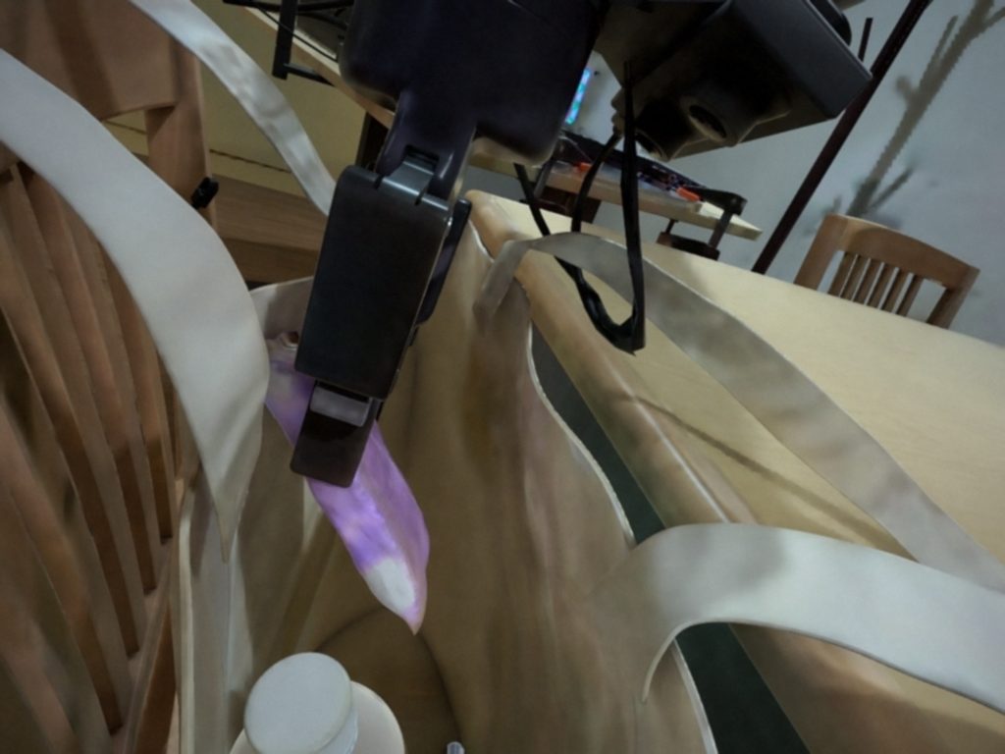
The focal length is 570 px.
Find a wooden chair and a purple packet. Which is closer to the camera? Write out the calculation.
Wooden chair: pixel (843, 229), depth ≈ 104.6 cm
Purple packet: pixel (384, 527), depth ≈ 20.3 cm
Compare the depths: 20.3 < 104.6
Closer to the camera: purple packet
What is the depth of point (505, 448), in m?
0.290
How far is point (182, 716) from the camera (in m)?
0.100
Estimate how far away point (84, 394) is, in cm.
26.2
